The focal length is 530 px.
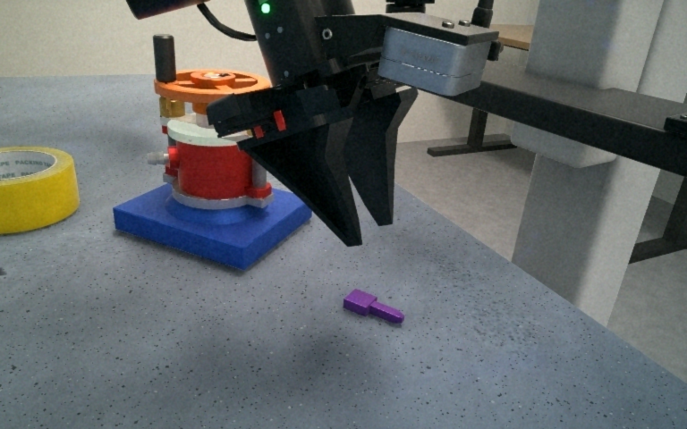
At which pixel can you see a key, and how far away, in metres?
(356, 305), 0.391 metres

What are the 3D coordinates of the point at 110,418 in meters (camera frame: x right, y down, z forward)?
(-0.128, 0.113, 0.292)

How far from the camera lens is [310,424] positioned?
29.8cm

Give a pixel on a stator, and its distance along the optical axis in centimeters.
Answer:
[199, 171], 44.7 centimeters

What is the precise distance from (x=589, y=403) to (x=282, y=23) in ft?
0.946

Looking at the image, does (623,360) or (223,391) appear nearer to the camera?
(223,391)

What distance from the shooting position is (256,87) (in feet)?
1.434

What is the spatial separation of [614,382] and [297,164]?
251mm

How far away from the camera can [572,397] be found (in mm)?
332

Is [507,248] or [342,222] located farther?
[507,248]

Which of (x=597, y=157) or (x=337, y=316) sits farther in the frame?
(x=597, y=157)

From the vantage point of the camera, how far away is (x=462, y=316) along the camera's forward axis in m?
0.402

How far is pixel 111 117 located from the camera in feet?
2.660

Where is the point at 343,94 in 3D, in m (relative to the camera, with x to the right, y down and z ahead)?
(0.000, -0.066, 0.293)

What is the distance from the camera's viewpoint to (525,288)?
1.461ft

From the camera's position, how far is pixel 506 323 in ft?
1.304

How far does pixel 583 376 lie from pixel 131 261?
1.159ft

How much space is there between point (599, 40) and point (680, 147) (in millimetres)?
200

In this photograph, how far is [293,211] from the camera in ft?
1.619
